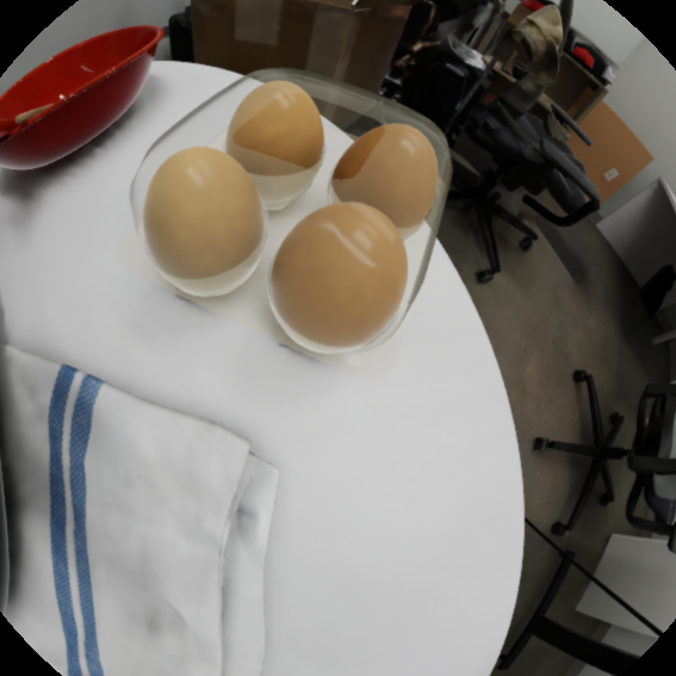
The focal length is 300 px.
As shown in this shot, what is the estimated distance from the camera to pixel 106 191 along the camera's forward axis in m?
0.117

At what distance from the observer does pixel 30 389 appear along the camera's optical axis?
79 millimetres

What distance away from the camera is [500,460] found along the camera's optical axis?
0.121 meters

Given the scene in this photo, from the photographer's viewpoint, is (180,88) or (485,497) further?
(180,88)

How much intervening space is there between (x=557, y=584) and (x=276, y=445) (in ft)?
4.668

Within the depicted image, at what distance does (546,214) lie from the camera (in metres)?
0.764

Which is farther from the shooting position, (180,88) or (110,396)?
(180,88)

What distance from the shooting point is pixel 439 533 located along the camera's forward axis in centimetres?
10.6

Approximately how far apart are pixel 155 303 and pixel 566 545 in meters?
1.591

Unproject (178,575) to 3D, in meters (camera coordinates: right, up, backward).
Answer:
(-0.059, -0.087, -0.074)

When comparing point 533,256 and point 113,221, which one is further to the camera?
point 533,256

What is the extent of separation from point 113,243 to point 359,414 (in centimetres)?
13.9

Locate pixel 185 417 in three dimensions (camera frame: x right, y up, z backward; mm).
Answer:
(-54, -28, -94)

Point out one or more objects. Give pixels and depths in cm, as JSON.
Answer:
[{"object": "desk chair", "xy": [657, 464], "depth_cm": 45.8}, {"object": "red bowl", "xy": [118, 94], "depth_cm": 10.1}]

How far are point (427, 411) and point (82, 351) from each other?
0.499ft

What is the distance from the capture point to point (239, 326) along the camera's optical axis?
11.4 centimetres

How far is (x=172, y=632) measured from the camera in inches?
2.49

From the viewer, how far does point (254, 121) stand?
0.268 feet
